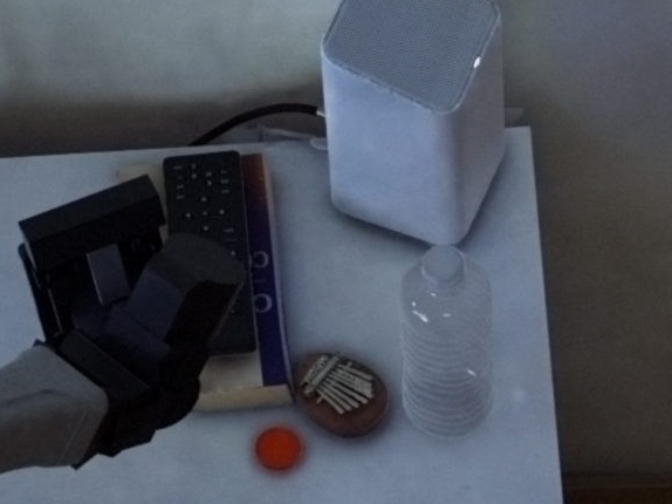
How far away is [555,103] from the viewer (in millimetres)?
4293

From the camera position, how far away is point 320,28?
420.3 cm

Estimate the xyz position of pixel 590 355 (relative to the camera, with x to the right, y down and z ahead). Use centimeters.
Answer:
(20.0, 8.1, 461.3)

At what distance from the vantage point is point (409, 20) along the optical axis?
4052mm

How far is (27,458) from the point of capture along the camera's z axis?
12.015 ft

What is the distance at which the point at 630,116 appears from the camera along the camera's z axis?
4.309m

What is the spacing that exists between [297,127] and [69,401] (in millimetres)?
691

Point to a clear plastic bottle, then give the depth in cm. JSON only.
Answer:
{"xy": [441, 352], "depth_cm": 400.3}

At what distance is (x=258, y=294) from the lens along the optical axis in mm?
4147

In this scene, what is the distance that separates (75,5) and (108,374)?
1.693ft

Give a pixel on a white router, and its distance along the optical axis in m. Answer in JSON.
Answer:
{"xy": [409, 22], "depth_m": 4.051}

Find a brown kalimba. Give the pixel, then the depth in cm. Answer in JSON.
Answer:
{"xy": [356, 396], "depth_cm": 410.7}

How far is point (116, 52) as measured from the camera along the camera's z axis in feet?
13.870

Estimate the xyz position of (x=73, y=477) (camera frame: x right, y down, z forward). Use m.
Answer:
(-0.184, 0.158, 4.108)

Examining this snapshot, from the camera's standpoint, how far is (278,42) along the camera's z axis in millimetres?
4219

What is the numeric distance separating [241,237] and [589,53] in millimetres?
297
